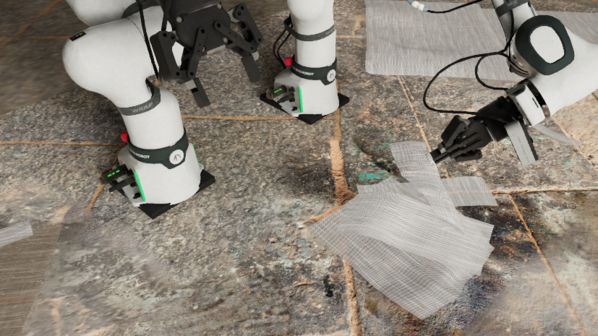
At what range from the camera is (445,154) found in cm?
95.9

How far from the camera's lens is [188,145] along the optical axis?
1064 mm

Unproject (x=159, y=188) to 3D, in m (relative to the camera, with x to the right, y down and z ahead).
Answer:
(-0.298, 0.045, 1.054)

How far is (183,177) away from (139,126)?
15.4cm

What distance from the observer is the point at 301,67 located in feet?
4.229

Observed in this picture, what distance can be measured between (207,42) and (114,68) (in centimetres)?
30.1

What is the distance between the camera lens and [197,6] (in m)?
0.601

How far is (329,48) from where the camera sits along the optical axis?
1260mm

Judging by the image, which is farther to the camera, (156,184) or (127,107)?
(156,184)

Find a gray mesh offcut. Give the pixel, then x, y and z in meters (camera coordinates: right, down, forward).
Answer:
(421, 165), at (0.245, -0.004, 0.958)

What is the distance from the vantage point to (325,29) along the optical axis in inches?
47.70

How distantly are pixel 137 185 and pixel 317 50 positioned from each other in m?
0.551

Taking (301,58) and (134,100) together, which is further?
(301,58)

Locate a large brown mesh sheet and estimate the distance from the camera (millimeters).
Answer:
[28, 259], 967 millimeters

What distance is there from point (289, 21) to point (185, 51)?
702 mm

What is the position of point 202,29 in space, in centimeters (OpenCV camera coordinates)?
(-12.1, -17.5, 62.2)

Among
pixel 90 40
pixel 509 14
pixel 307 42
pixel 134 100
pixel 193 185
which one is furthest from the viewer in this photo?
pixel 307 42

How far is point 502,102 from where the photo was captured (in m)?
0.906

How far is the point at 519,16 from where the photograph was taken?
3.211 ft
